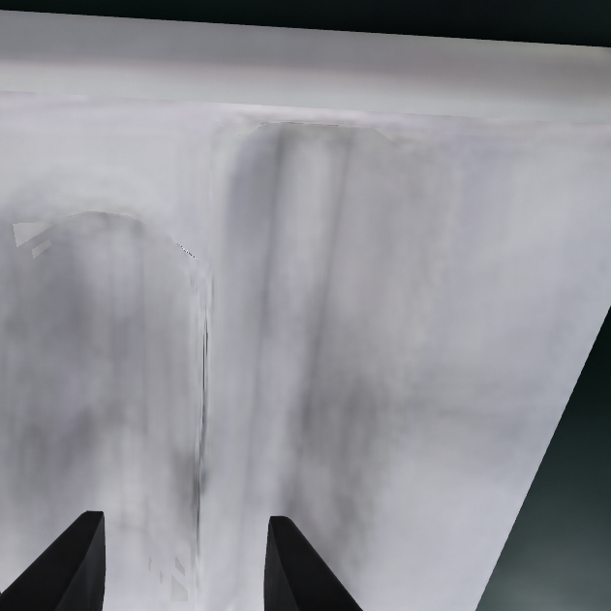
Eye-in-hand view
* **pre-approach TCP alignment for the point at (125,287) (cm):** 1.0 to the left and 3.4 up
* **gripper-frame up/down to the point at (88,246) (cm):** 4.3 up
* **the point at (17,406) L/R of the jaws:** left
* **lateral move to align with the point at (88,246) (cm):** 1.4 to the left
